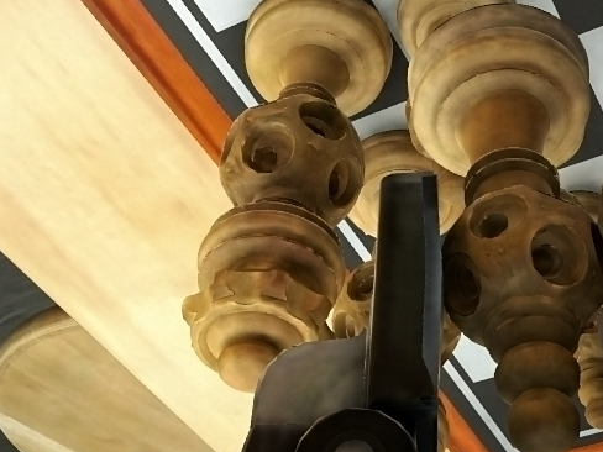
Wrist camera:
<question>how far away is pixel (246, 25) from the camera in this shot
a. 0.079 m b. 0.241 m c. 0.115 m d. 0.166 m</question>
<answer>b</answer>
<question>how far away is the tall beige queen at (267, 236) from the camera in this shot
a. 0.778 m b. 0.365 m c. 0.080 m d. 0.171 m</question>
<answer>d</answer>
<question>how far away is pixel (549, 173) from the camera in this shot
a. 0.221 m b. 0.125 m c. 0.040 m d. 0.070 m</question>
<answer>b</answer>
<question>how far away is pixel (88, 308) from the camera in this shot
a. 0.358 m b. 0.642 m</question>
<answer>a</answer>
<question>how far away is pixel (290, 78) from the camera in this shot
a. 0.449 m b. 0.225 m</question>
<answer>b</answer>
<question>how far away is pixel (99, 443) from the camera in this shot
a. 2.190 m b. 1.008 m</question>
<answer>b</answer>
